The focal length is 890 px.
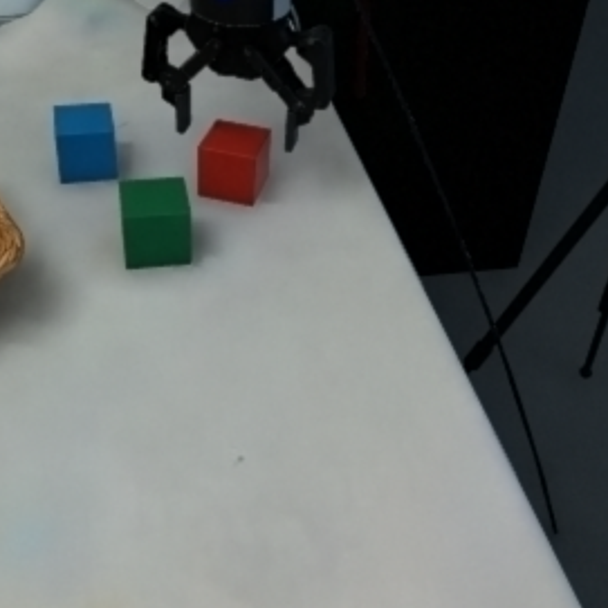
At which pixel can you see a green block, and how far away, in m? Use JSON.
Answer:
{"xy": [164, 229], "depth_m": 0.647}

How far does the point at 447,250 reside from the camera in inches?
72.34

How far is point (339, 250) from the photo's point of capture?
70.2 centimetres

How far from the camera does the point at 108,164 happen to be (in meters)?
0.740

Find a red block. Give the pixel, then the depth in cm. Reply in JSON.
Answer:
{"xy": [236, 167], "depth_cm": 71.3}

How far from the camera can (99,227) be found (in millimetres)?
703

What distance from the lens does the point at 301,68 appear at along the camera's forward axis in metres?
0.936

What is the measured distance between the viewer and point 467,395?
1.953 ft

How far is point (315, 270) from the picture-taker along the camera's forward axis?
68.1cm

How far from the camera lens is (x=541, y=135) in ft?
5.553

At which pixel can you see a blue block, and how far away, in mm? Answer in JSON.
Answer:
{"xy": [90, 162], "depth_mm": 735}

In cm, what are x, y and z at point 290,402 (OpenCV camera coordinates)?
(-0.9, 6.2, 57.9)

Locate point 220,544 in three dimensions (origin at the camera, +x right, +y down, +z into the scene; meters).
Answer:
(-0.046, 0.129, 0.499)
